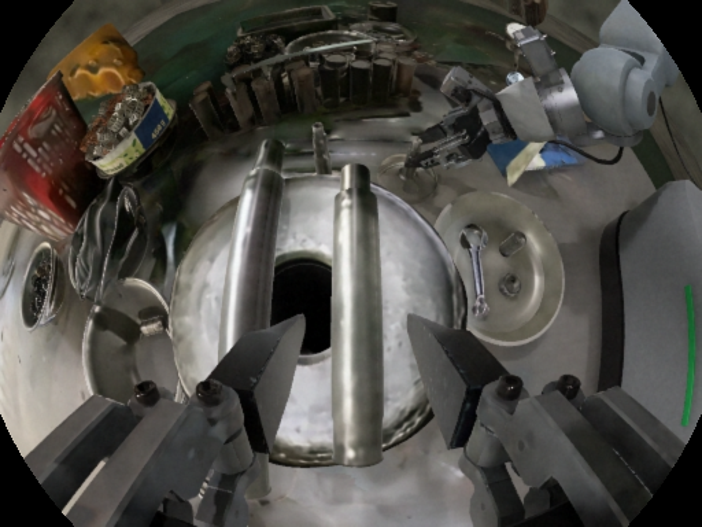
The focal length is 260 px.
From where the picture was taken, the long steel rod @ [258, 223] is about 120 mm away.
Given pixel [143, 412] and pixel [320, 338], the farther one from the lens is pixel [320, 338].
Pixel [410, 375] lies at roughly 117 mm from the camera.
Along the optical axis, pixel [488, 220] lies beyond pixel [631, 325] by 174 mm.
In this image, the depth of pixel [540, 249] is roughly 345 mm.
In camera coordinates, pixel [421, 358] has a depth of 80 mm.
